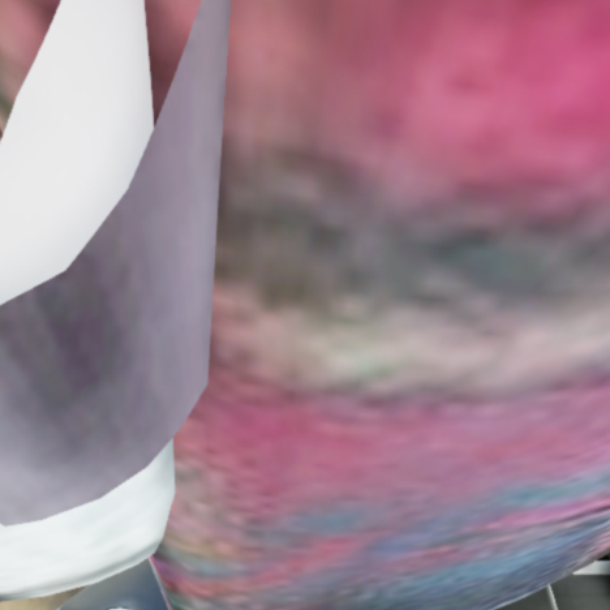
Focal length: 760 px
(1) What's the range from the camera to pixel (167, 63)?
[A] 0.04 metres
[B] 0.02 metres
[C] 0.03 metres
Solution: B
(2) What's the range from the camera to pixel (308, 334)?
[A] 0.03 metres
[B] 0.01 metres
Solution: A
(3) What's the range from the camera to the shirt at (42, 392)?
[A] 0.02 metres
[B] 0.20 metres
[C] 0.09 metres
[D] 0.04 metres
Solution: A
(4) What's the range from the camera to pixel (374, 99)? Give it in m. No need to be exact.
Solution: 0.02 metres
